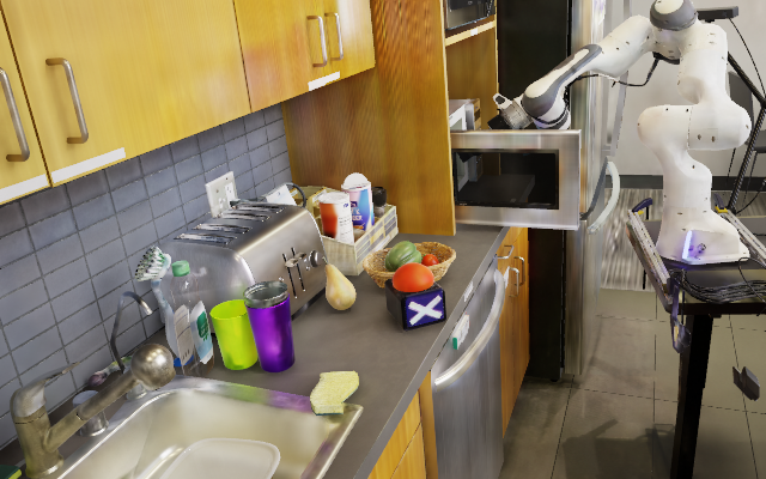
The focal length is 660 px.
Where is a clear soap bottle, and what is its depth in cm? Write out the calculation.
Position in the image: (199, 361)
Endpoints: (183, 276), (200, 378)
Size in the image = √((200 − 183)² + (378 − 276)²) = 103 px
True size ≈ 19.7 cm
Depth = focal length × true size ÷ size in the image = 660 × 19.7 ÷ 103 = 126.2 cm
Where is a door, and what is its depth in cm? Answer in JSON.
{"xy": [520, 248], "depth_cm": 225.3}
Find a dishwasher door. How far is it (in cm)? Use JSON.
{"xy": [460, 410], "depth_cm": 150.7}
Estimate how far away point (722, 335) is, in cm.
280.7
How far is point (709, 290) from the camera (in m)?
1.546
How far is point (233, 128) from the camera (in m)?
1.669
